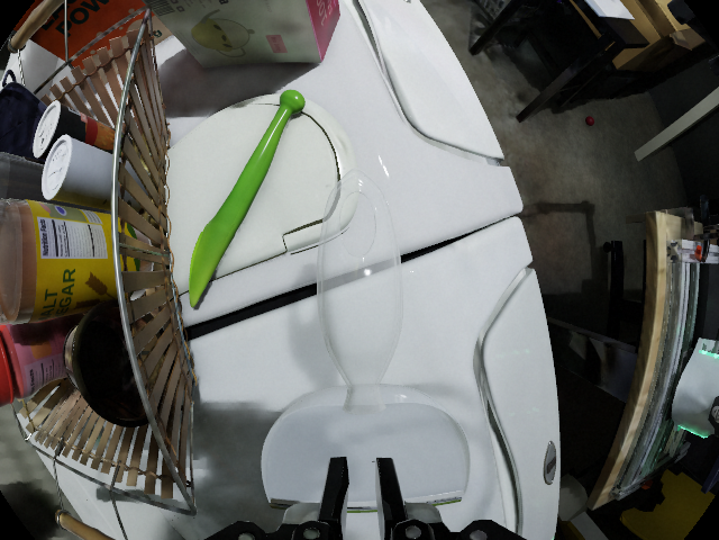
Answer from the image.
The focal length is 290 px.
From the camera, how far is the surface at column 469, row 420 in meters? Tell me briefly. It's 0.223m away.
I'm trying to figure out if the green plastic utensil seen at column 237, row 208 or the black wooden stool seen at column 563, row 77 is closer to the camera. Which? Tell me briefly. The nearer one is the green plastic utensil.
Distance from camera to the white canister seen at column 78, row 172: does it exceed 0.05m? yes
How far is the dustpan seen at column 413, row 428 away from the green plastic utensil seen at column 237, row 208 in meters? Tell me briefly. Estimated: 0.221m.
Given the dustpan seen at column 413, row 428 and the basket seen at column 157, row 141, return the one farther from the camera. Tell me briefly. Farther: the dustpan
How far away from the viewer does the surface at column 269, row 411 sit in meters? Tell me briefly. 0.219m or so.
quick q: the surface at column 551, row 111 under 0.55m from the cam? no
